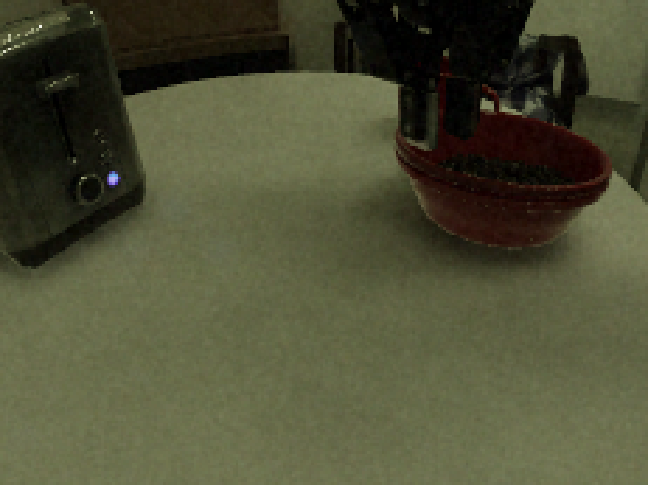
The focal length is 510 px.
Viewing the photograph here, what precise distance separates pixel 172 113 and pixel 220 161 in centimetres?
22.6

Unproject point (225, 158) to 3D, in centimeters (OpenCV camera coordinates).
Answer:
(-10.2, -9.0, 53.1)

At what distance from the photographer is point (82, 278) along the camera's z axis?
36.5 cm

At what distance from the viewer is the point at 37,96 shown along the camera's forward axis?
1.123 ft

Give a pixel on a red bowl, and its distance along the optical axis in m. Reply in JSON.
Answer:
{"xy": [475, 211], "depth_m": 0.326}

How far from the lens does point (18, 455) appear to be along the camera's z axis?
0.229 metres

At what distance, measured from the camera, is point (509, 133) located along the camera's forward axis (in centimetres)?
42.8

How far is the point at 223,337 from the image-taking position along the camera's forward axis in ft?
0.973

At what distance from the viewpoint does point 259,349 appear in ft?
0.939

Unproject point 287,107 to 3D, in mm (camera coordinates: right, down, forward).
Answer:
(-49, -179, 666)

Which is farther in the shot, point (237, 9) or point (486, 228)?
point (237, 9)

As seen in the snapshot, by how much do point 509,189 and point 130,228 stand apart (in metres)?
0.303

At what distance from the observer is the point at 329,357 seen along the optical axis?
0.908 feet

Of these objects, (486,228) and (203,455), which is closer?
(203,455)

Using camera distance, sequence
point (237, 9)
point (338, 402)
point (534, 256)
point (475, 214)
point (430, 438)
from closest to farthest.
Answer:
point (430, 438)
point (338, 402)
point (475, 214)
point (534, 256)
point (237, 9)

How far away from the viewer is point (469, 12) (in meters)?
0.265

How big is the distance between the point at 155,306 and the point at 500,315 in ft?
0.726

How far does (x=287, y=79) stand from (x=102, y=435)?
666 mm
